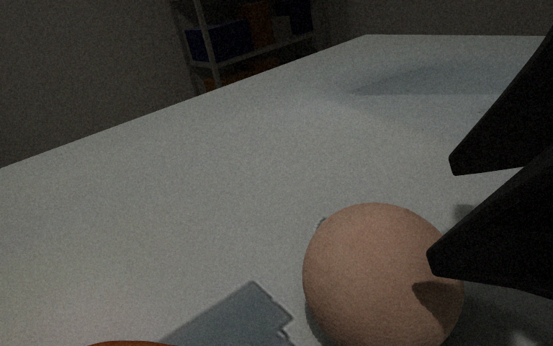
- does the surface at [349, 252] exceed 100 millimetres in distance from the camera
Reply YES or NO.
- YES.
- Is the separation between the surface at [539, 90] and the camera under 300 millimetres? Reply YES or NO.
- YES.
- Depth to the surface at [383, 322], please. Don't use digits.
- One hundred sixty-seven millimetres.
